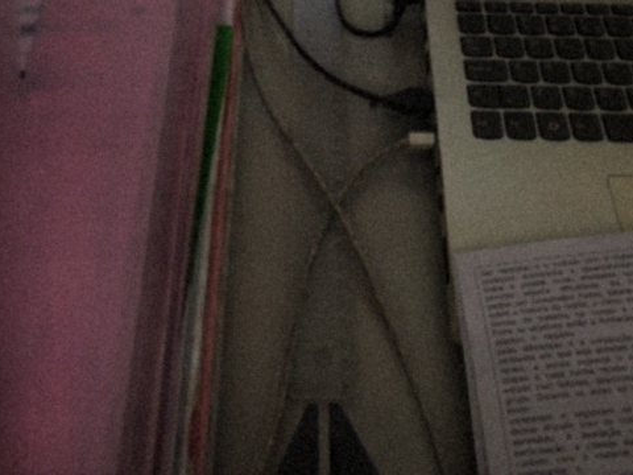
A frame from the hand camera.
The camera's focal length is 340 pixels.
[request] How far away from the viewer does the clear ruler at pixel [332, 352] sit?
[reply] 0.172 meters
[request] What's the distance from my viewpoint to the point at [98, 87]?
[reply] 0.150 meters
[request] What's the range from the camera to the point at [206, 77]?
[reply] 0.189 meters
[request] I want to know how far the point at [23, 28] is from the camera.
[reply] 0.162 meters
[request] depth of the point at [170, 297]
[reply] 0.145 meters
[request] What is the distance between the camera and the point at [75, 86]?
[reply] 0.151 meters
